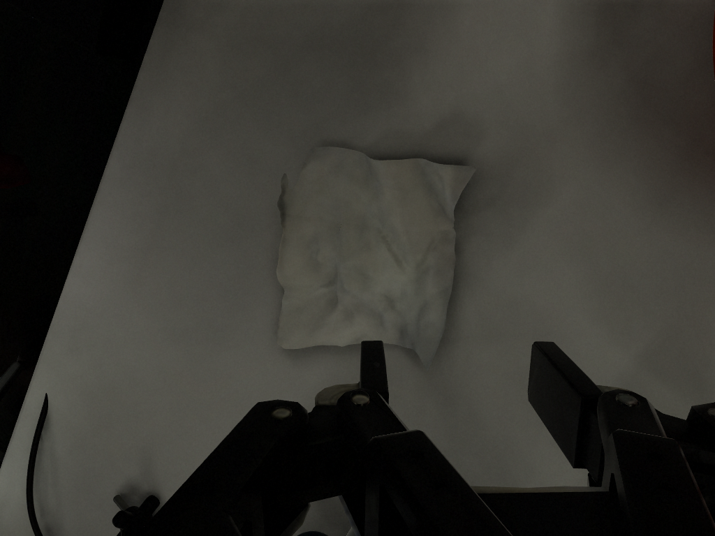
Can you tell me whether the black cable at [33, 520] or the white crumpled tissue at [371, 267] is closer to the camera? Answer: The white crumpled tissue.
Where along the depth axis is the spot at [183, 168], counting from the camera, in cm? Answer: 31.8 centimetres.
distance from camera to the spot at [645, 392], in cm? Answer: 23.0 centimetres.
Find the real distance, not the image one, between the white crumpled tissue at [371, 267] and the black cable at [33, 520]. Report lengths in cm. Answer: 41.3 centimetres.
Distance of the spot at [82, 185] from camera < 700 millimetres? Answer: No.
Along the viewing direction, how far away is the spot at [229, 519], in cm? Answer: 8.1 centimetres.
